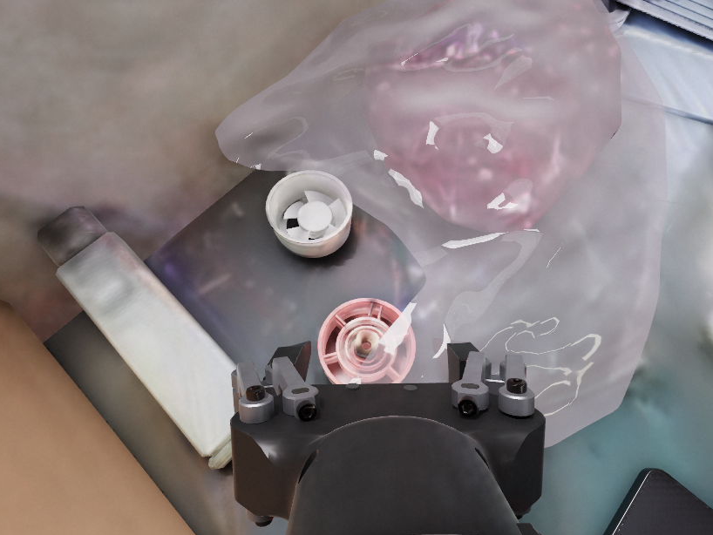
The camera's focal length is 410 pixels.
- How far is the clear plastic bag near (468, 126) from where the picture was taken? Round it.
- Close to 23 cm.
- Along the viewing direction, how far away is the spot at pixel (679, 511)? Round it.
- I'd estimate 21 cm.
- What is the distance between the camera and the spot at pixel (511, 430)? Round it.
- The depth is 11 cm.
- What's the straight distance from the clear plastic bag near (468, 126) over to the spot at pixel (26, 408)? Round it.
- My estimate is 26 cm.
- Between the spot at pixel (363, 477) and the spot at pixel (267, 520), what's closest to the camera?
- The spot at pixel (363, 477), it seems.
